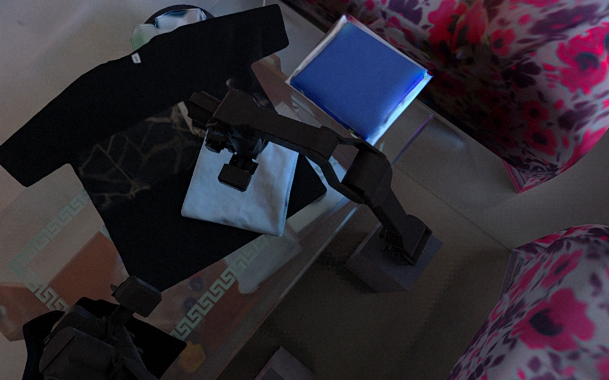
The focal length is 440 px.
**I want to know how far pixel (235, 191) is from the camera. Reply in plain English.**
The camera is 101.9 cm from pixel (235, 191).

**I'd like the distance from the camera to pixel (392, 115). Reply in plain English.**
107.0 cm, roughly.

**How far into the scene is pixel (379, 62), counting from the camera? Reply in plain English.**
Around 108.9 cm.

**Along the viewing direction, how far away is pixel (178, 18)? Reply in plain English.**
About 132.1 cm.

